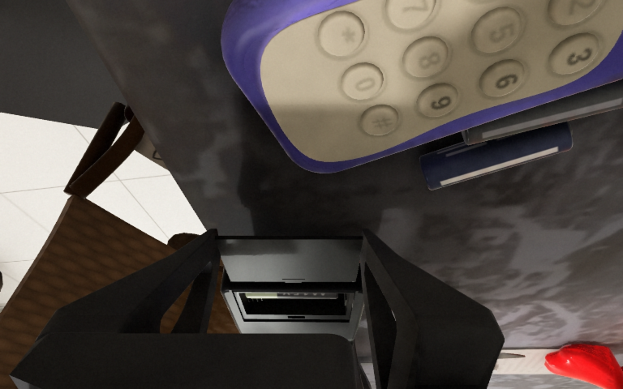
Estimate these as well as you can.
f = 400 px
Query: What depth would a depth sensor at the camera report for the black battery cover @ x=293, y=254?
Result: About 6.7 inches.
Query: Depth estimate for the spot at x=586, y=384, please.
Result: About 17.9 inches.
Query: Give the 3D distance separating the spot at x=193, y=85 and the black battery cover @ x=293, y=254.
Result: About 3.1 inches.
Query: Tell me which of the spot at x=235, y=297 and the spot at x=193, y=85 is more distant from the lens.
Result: The spot at x=235, y=297.
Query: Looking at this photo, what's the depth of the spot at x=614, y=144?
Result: About 6.0 inches.
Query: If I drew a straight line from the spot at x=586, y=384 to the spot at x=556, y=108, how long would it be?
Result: About 18.8 inches.
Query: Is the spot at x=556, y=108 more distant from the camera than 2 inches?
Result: Yes.
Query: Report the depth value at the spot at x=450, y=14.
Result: About 3.5 inches.
